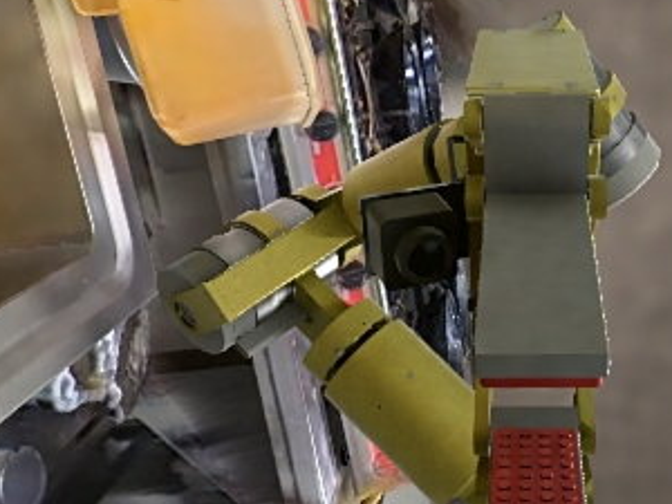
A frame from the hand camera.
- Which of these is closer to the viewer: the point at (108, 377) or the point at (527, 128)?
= point at (527, 128)
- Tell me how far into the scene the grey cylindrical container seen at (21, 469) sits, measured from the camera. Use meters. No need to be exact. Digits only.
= 1.57
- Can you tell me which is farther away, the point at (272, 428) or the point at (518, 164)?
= point at (272, 428)
